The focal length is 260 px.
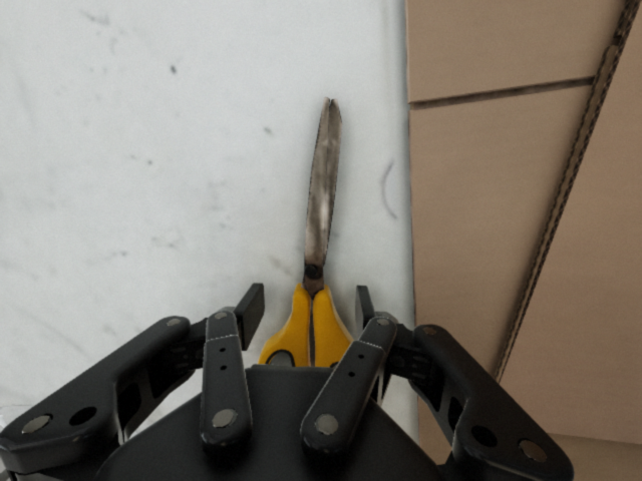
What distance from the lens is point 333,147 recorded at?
0.137 metres

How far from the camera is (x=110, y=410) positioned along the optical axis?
0.236 feet

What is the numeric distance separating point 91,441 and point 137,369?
1.03 inches

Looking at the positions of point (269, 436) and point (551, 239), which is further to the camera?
point (551, 239)

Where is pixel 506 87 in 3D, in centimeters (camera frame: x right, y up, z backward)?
(8.9, 7.4, -12.5)

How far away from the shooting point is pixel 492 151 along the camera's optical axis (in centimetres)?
13.3

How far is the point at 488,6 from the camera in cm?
11.7

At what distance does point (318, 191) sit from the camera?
142mm

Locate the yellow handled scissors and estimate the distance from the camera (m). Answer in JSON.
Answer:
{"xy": [325, 323], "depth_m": 0.159}

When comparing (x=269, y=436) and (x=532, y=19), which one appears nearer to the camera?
(x=269, y=436)

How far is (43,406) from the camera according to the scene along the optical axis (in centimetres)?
7.2

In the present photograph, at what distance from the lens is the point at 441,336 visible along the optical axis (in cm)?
10.4

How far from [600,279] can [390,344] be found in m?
0.131

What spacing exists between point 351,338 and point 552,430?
0.473ft

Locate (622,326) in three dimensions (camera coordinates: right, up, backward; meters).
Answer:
(0.172, -0.049, -0.147)

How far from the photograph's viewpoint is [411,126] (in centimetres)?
13.2

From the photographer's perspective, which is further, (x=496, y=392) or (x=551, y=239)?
(x=551, y=239)

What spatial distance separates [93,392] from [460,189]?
0.562 feet
